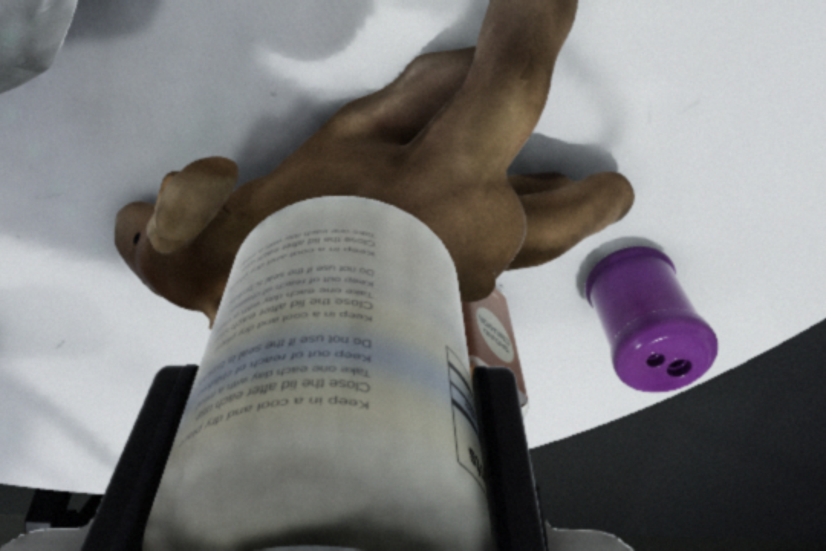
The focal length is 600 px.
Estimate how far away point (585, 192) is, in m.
0.238
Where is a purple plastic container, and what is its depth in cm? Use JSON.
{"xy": [627, 276], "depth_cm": 28.7}
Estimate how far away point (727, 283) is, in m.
0.316
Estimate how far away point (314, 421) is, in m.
0.071
